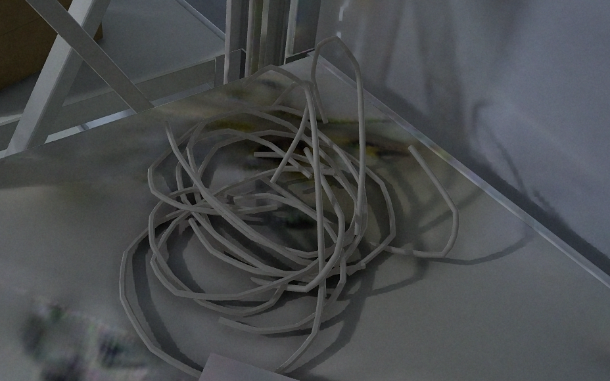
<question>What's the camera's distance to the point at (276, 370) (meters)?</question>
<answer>Approx. 0.337 meters</answer>
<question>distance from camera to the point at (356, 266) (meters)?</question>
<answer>Approx. 0.396 meters</answer>
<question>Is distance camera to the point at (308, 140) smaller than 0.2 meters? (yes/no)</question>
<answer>No</answer>
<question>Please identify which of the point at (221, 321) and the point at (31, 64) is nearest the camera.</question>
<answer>The point at (221, 321)</answer>
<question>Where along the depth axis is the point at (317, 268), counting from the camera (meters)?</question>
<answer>Approx. 0.383 meters</answer>
